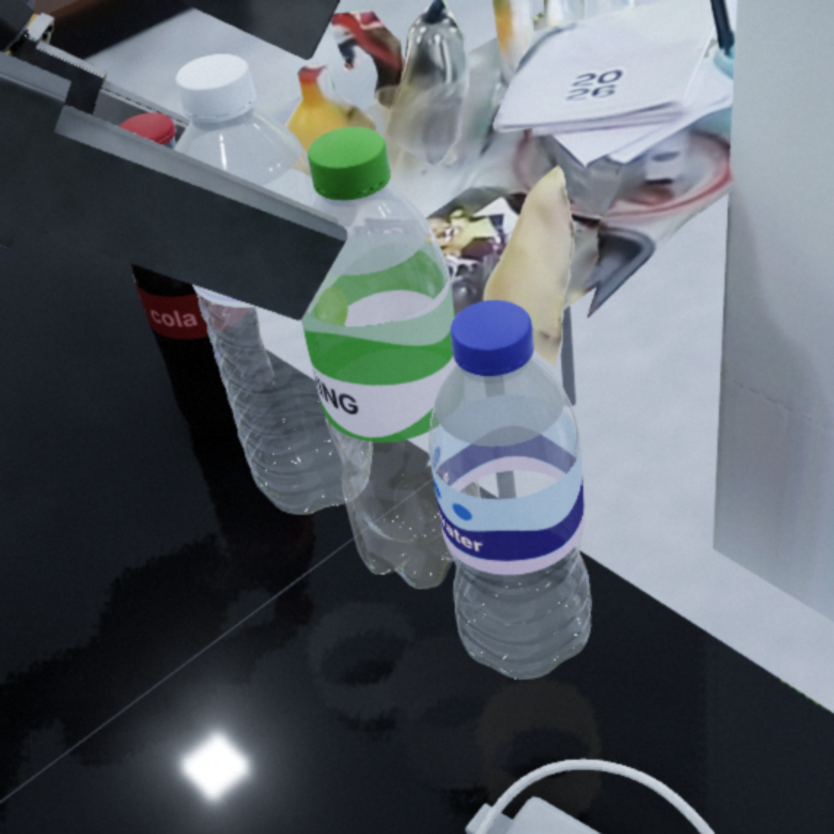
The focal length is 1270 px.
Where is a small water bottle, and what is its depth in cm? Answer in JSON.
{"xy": [506, 423], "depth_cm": 47.7}
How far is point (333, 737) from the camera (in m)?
0.569
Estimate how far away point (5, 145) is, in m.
0.194
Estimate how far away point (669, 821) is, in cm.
52.2
